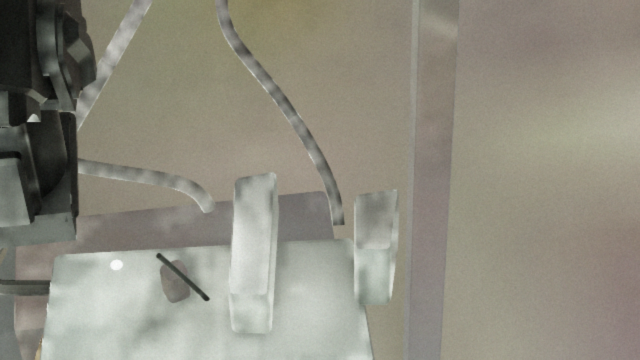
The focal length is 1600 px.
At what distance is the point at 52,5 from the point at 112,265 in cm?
42.7

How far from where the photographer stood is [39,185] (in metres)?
0.698

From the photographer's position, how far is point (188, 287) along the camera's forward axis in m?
1.001

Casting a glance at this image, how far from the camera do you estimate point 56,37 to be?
62.0cm

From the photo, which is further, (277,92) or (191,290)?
(191,290)

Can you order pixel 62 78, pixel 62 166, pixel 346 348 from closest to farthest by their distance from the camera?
pixel 62 78 < pixel 62 166 < pixel 346 348

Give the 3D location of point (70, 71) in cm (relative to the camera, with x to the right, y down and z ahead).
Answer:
(-10.0, -4.3, 64.0)

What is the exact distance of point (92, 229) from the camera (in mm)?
1085

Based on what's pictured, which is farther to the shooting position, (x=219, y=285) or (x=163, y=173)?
(x=219, y=285)

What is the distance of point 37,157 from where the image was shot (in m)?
0.688

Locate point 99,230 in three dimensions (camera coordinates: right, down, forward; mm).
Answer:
(-150, 34, 1084)

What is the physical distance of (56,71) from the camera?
0.628 m

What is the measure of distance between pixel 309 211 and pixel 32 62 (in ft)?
1.642

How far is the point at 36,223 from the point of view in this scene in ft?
2.303

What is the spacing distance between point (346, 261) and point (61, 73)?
0.425m

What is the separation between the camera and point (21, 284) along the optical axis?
1.036 meters

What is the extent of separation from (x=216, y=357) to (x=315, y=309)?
7.0 centimetres
